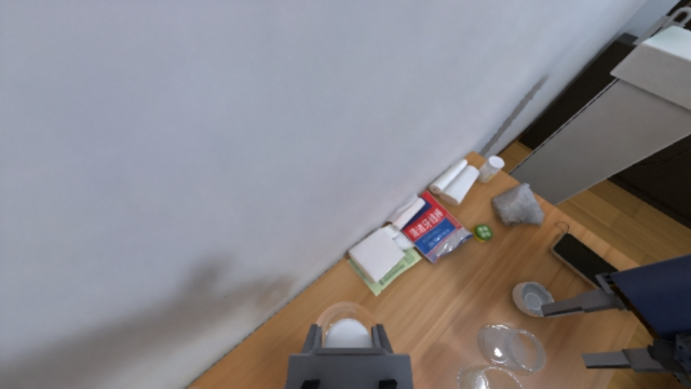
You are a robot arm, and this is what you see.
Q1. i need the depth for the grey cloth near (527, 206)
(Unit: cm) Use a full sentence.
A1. From where the picture was taken, the grey cloth near (527, 206) is about 54.2 cm away.

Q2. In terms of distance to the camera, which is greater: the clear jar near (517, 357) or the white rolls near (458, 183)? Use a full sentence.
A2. Of the two, the clear jar near (517, 357) and the white rolls near (458, 183), the farther is the white rolls.

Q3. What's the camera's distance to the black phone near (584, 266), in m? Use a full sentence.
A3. The z-distance from the camera to the black phone near (584, 266) is 0.485 m.

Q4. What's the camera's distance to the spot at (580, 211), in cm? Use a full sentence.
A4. The distance from the camera to the spot at (580, 211) is 138.5 cm.

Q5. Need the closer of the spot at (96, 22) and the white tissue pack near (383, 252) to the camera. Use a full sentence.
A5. Between the spot at (96, 22) and the white tissue pack near (383, 252), the one closer to the camera is the spot at (96, 22).

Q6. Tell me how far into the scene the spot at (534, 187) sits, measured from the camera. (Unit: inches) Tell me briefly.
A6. The spot at (534, 187) is at a depth of 29.4 in.

